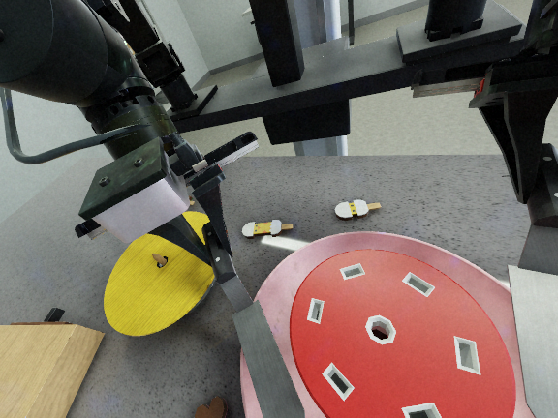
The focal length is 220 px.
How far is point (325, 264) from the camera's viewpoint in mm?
163

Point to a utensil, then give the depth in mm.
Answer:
[249, 321], 191 mm

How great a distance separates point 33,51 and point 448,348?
238 millimetres

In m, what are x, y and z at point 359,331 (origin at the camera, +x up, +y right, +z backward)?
(-0.070, 0.044, -0.132)

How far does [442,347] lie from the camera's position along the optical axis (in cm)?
12.1

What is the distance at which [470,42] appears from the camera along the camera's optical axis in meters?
0.319

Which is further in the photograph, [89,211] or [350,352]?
[350,352]

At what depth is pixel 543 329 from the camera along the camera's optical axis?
0.493ft

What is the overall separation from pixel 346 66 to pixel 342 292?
417mm

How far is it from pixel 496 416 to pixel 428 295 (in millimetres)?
50

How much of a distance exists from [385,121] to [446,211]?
1.718 m

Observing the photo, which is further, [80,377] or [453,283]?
[80,377]

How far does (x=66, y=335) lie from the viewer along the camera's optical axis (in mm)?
240

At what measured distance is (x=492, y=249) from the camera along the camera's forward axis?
0.246m

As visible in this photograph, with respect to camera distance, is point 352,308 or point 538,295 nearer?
point 352,308

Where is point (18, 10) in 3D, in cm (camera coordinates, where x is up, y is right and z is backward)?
(8.4, -11.0, -8.0)

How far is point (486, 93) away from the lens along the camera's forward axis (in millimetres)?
160

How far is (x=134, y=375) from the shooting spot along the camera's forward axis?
23.8cm
